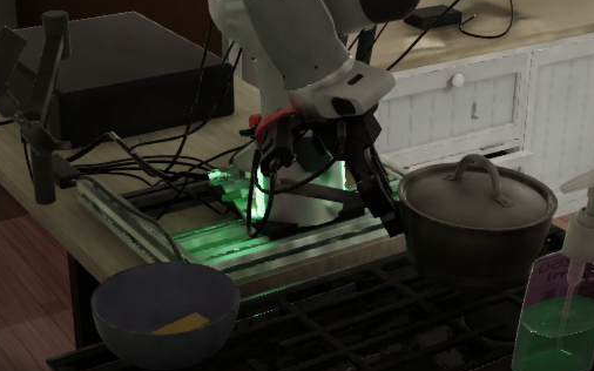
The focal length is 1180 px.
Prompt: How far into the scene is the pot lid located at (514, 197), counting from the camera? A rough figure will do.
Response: That's 1.4 m.

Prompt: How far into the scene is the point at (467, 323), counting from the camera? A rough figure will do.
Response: That's 1.5 m.

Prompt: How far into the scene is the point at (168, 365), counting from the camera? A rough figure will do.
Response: That's 1.3 m.

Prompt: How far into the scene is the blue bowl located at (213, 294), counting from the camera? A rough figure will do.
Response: That's 1.4 m.

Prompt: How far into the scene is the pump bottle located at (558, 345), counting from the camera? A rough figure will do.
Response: That's 0.9 m.

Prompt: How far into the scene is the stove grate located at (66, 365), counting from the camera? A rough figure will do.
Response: That's 1.4 m.

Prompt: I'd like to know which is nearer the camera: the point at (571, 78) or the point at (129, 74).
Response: The point at (129, 74).

